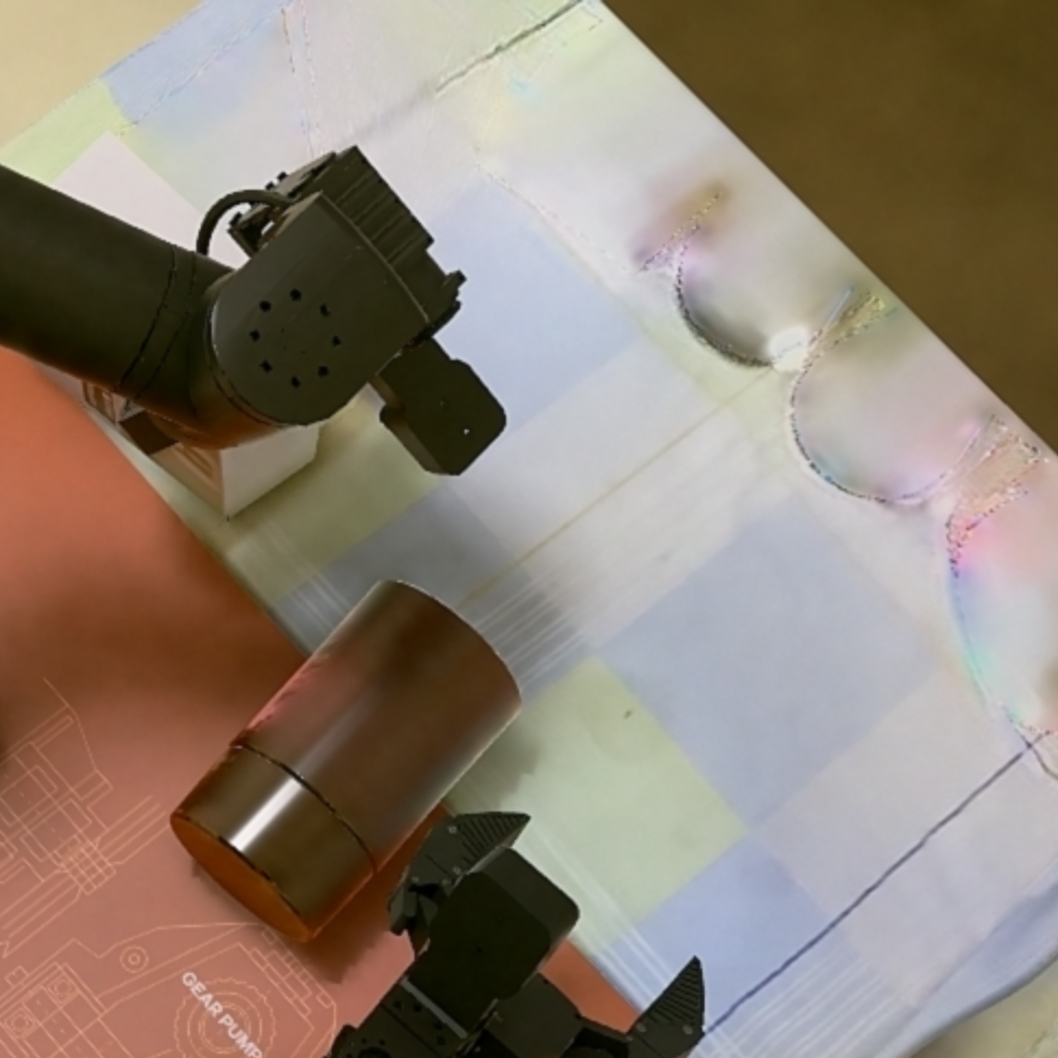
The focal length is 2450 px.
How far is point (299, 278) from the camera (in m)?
1.094
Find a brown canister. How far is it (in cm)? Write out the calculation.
Pixel: (402, 696)
Edge pixels: (227, 890), (471, 626)
Size in pixels = √((471 − 227)² + (890 − 626)²) = 359 px
True size ≈ 19.8 cm
Distance = focal length × true size / size in pixels = 2450 × 19.8 / 359 = 135.1 cm
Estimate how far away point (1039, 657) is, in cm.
148.1
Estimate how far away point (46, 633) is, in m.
1.432
